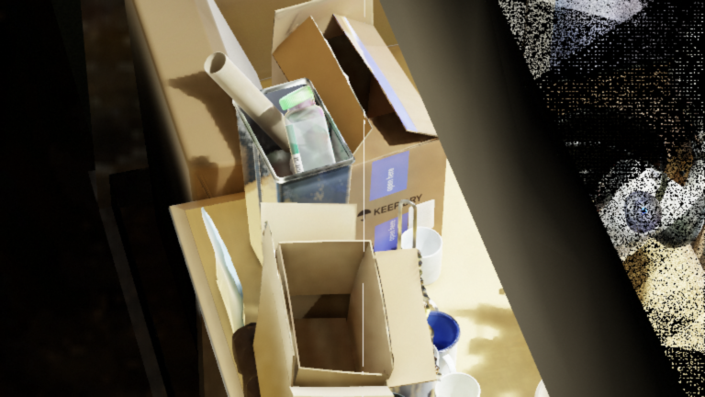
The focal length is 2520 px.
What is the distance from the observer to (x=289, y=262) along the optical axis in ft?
13.53

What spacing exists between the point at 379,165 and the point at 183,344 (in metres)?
1.20

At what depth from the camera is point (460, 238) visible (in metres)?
4.67

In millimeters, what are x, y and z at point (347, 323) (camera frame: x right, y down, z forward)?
(-9, 215, 4326)

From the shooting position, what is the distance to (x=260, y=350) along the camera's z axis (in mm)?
4268

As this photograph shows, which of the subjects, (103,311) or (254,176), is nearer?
(254,176)

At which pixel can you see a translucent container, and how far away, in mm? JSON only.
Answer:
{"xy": [298, 117], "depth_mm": 4318}

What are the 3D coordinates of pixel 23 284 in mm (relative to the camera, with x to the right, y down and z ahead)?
(-740, 193, 5661)

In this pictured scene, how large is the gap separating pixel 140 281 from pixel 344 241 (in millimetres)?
1487

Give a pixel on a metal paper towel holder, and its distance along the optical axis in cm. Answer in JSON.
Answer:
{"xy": [414, 245], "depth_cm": 437.1}

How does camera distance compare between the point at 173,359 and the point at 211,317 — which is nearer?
the point at 211,317

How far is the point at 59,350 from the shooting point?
5527 mm

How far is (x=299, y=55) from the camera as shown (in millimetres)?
4558

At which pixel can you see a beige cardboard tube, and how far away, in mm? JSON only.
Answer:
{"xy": [256, 108], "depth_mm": 4371}

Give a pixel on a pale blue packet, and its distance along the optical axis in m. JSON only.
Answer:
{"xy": [224, 266], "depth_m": 4.344}

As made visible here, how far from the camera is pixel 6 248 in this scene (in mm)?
5736

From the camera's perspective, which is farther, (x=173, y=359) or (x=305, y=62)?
(x=173, y=359)

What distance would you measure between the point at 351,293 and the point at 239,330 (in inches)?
9.62

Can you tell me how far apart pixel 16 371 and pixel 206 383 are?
2.127 ft

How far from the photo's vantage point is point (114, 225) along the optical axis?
226.45 inches

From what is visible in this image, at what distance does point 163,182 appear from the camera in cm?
524.8
